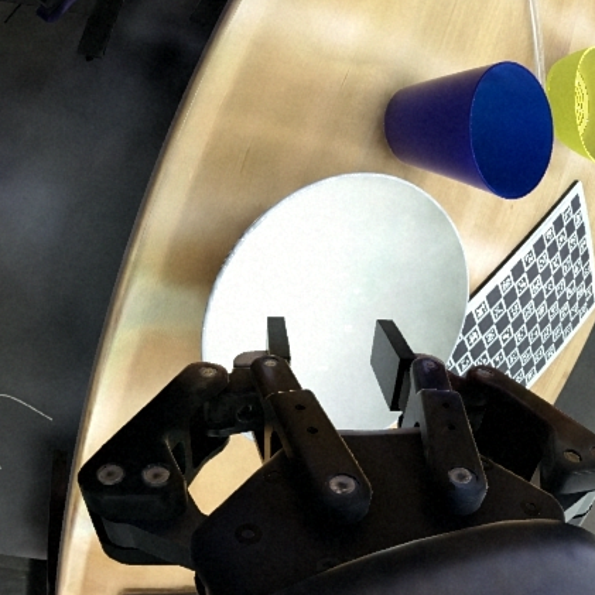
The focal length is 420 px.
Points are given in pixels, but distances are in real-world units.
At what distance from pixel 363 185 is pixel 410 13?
16.3 cm

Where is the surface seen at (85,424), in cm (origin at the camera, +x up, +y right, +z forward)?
(-9.2, -15.3, 27.1)

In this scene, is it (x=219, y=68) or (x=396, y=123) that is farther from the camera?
(x=396, y=123)

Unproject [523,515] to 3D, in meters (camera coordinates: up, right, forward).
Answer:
(-0.046, 0.049, 0.074)

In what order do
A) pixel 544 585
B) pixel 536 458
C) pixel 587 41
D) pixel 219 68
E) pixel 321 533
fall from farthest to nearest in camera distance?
pixel 587 41 → pixel 219 68 → pixel 536 458 → pixel 321 533 → pixel 544 585

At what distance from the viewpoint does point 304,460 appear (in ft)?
0.268

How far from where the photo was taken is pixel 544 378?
50.2cm

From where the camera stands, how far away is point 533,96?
0.221 meters

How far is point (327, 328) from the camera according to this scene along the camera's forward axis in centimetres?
30.8

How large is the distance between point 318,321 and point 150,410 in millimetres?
213

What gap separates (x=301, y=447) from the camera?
0.280ft

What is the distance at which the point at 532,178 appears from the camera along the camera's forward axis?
0.777 feet

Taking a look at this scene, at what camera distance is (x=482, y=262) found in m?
0.371

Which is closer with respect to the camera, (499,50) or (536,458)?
(536,458)

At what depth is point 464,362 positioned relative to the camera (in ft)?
1.308

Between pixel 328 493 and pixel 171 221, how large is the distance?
0.696 ft

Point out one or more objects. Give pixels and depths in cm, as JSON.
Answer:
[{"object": "blue cup", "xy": [510, 127], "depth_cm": 25.2}]

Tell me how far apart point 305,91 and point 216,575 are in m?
0.265
